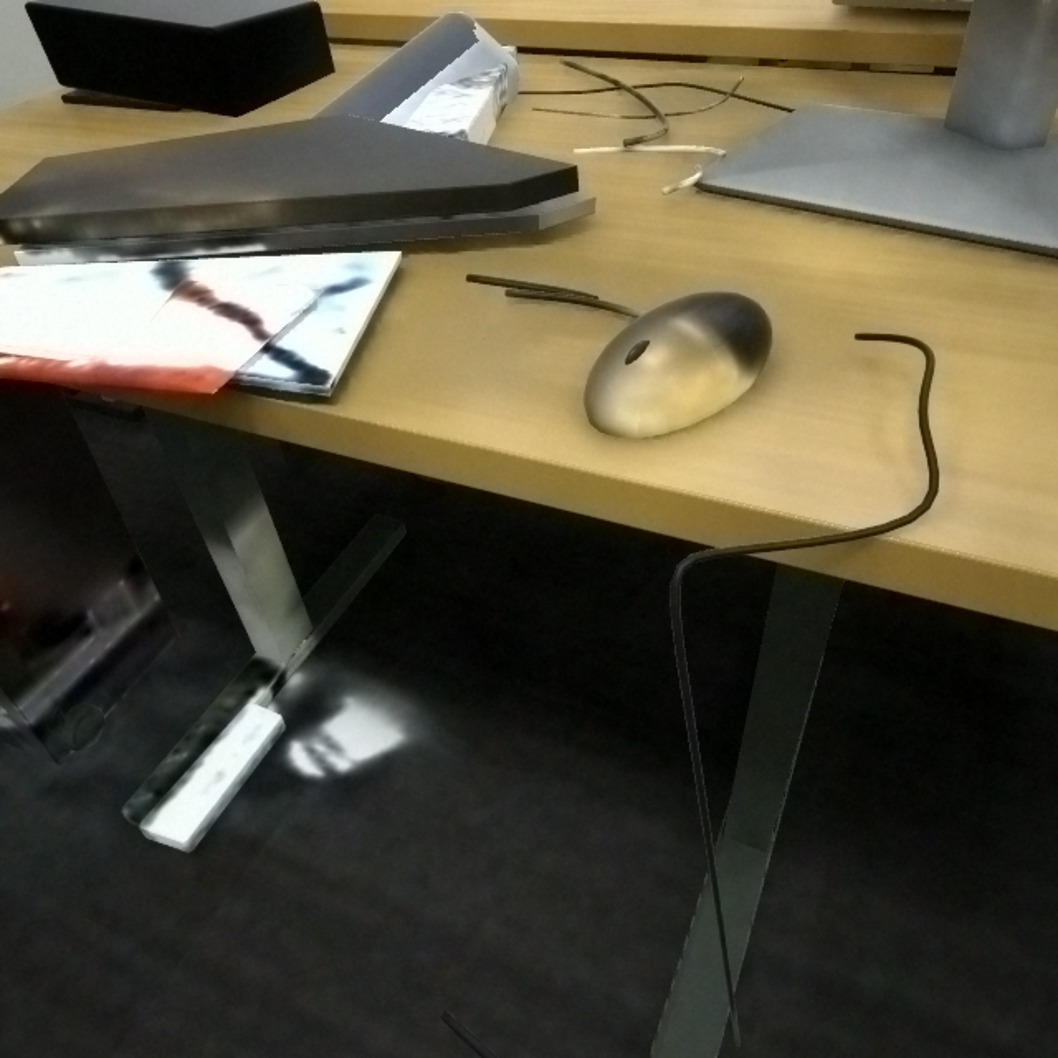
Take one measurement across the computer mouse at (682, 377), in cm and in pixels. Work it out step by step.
Actual span: about 5.4 cm
Endpoints: (649, 310), (703, 418)
Span in the image = sqrt((703 - 649)^2 + (418 - 310)^2) = 121 px
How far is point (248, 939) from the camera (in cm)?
92.2
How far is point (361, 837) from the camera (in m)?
1.00
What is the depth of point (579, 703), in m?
1.13
